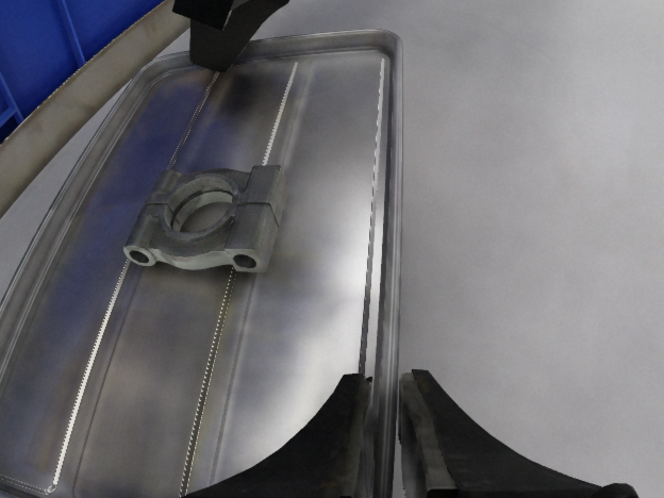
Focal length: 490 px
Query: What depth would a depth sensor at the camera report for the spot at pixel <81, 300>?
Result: 16.1 cm
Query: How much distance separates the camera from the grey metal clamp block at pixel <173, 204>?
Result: 16.7 cm
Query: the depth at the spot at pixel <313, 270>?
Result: 15.3 cm
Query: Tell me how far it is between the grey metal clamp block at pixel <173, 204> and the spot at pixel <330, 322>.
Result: 7.2 cm
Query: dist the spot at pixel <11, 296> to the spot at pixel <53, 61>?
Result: 20.4 cm
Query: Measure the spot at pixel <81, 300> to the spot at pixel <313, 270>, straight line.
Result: 8.6 cm
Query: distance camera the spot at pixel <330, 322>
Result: 14.0 cm
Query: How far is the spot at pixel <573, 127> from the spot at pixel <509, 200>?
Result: 7.5 cm
